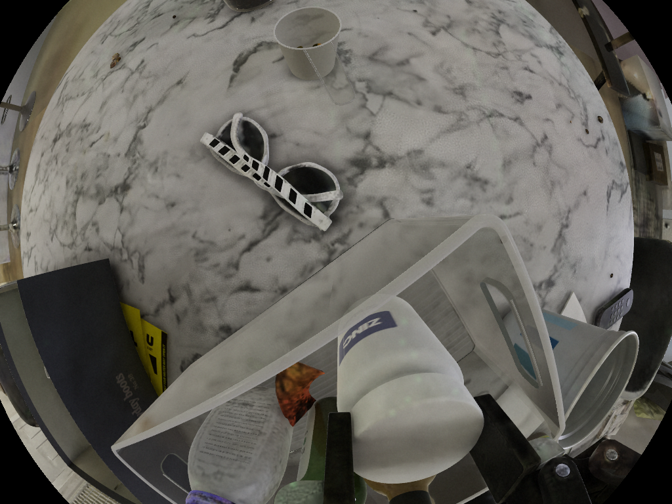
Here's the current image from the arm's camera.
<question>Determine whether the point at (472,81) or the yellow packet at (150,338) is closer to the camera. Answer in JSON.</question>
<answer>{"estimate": "point at (472,81)"}</answer>
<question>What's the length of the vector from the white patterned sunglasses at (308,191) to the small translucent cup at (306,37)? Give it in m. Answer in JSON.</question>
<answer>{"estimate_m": 0.136}</answer>
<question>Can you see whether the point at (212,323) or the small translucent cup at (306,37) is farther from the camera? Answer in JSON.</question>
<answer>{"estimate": "point at (212,323)"}</answer>
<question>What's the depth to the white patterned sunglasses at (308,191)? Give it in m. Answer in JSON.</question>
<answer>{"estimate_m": 0.183}</answer>
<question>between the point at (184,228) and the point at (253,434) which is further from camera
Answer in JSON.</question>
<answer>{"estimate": "point at (184,228)"}</answer>
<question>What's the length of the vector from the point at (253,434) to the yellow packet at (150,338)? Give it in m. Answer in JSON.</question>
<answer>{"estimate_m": 0.156}</answer>
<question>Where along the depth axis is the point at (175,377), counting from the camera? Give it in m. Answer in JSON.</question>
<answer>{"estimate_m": 0.212}</answer>
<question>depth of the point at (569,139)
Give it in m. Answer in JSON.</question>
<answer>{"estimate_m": 0.175}</answer>
